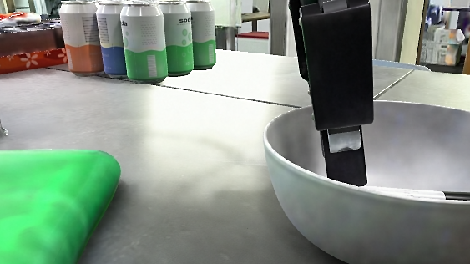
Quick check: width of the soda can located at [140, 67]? approximately 6.4 centimetres
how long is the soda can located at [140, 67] approximately 12.3 centimetres
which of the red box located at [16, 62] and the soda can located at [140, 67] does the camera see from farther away the red box
